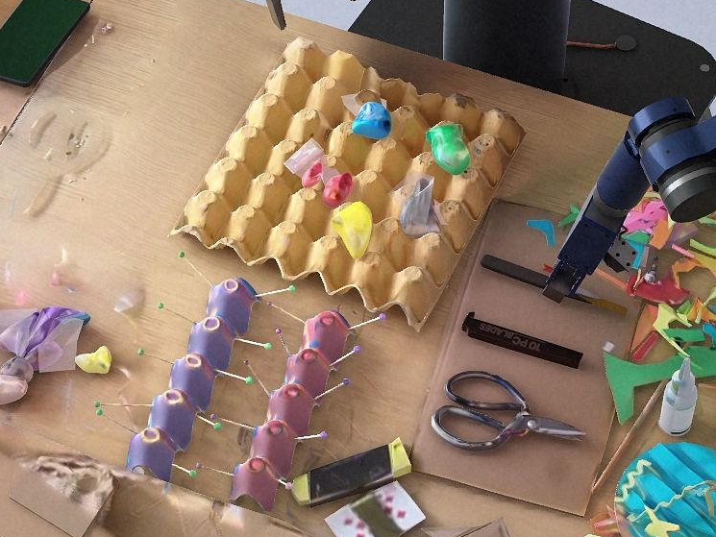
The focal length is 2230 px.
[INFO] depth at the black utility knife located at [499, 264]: 7.9 feet
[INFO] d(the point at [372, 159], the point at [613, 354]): 1.2 feet
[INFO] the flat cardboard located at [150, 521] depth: 7.4 feet
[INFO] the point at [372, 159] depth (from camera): 8.2 feet
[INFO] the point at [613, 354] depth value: 7.7 feet
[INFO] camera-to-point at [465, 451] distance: 7.5 feet
